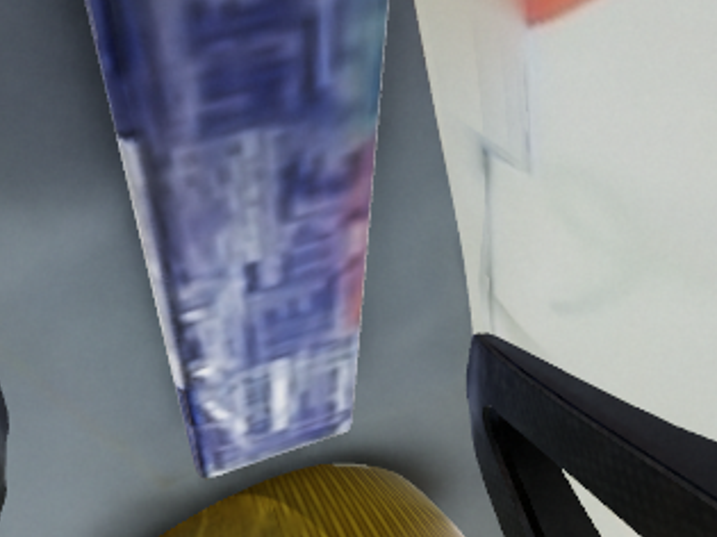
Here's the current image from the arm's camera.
Which of pixel x=549, y=192 and pixel x=203, y=110 is at the greater distance from the camera?
Pixel x=549, y=192, by depth.
Find the distance between pixel x=399, y=460 and pixel x=212, y=103. Report lengths in millimetres.
Straight line: 284 mm.
camera to pixel x=399, y=460 distance pls
Report lengths in millimetres.
I'd estimate 352 mm.
distance camera pixel x=299, y=137
Report lengths in millimetres.
134 mm.
Please tell me the depth of pixel x=212, y=103 as seen from the camera. Report lengths in millimetres.
Approximately 116 mm.
Let me check the distance from pixel x=217, y=10 to pixel x=299, y=137. Report lengths in millimetres.
Best guess: 41 mm.
Out of pixel x=217, y=10 and pixel x=388, y=269, which one is the farther away?
pixel x=388, y=269
